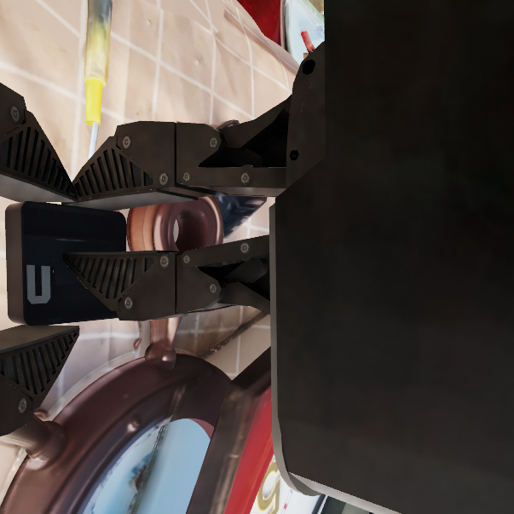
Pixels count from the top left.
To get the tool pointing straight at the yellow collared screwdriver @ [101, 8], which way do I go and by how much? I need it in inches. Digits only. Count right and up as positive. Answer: (0.6, 5.0)
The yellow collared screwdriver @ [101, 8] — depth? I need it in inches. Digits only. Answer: 8.6
